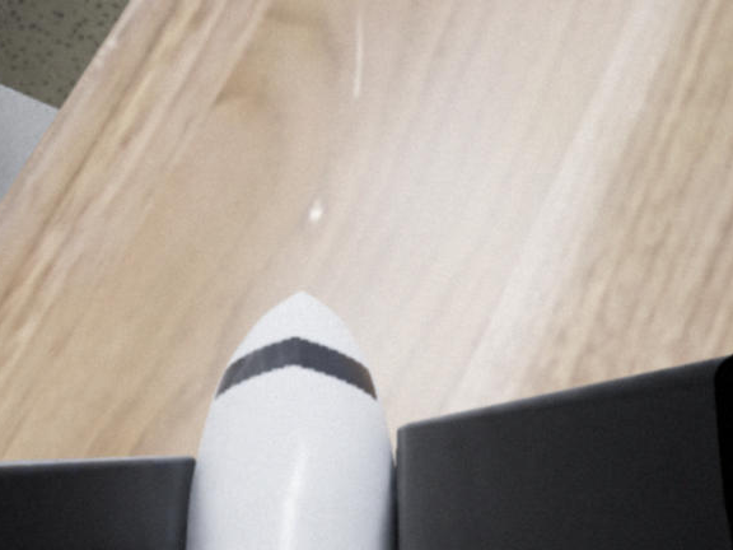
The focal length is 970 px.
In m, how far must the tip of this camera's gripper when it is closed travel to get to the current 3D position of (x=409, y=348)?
0.116

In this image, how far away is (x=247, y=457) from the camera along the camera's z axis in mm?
77

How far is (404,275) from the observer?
0.207 meters

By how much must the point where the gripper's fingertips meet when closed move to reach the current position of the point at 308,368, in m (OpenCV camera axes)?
(0.001, -0.014, -0.005)

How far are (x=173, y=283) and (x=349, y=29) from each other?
0.072 metres

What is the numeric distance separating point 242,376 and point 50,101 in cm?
120.6

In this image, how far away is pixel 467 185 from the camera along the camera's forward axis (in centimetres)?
21.3

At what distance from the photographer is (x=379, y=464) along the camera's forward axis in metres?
0.080

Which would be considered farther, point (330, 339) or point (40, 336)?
point (40, 336)

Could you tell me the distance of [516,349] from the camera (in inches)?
7.94

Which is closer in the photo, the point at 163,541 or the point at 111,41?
the point at 163,541

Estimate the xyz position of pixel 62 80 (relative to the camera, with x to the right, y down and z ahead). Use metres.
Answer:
(-0.381, -0.244, 1.212)

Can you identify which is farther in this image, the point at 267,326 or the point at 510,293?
the point at 510,293

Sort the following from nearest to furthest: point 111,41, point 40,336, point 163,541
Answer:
point 163,541
point 40,336
point 111,41

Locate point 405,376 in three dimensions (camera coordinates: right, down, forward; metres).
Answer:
(0.008, 0.021, 0.200)

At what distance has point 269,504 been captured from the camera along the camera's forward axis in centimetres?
7.5

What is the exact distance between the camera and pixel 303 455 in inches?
3.03

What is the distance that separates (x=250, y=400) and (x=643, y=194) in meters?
0.152

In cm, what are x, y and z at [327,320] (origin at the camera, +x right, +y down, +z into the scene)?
(-0.4, 0.4, 8.8)

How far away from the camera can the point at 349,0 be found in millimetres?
229

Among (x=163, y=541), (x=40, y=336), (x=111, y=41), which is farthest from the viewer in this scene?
(x=111, y=41)

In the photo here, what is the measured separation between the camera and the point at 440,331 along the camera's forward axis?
20.3 centimetres

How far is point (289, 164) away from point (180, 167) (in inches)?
0.96

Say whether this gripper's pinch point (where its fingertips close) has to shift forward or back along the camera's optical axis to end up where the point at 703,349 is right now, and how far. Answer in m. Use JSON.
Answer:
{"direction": "forward", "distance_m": 0.114}

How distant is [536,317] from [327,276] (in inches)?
1.77

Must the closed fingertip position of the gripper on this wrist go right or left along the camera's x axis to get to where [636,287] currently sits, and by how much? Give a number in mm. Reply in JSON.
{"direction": "right", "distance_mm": 64}

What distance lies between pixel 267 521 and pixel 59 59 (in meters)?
1.244
